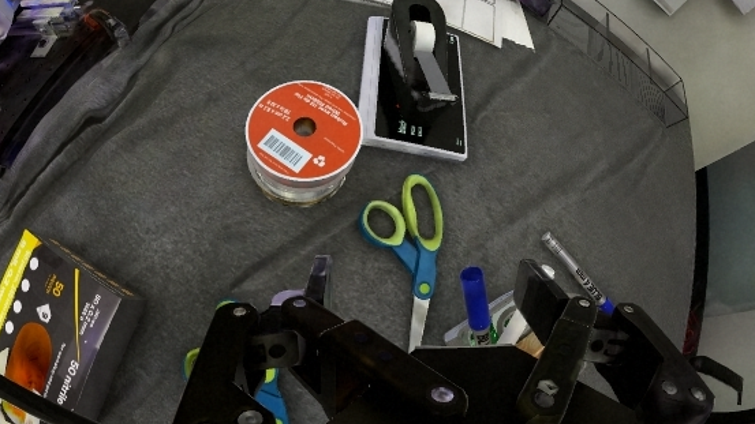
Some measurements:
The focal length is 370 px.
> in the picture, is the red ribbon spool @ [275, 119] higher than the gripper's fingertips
Yes.
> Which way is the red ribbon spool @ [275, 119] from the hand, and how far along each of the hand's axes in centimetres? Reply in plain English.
10.4 centimeters to the left, 6.5 centimeters up and 15.2 centimeters forward, gripper frame.
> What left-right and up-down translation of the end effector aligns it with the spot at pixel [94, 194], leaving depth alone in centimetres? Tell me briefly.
Just 30.7 centimeters to the left and 0.6 centimeters up.
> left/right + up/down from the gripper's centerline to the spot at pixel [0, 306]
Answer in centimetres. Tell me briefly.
35.2 centimeters to the left and 6.1 centimeters down.
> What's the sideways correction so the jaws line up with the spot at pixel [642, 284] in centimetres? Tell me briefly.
I'd say 37.0 centimeters to the right.
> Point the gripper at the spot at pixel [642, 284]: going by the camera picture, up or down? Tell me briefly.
Down from the camera's view.
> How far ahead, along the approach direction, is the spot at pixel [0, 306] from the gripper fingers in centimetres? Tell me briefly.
About 1.8 centimeters.
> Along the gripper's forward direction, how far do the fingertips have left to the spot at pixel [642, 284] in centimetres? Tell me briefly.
About 20.8 centimeters.
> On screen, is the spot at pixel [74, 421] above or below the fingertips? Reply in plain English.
In the camera image, the spot at pixel [74, 421] is below the fingertips.
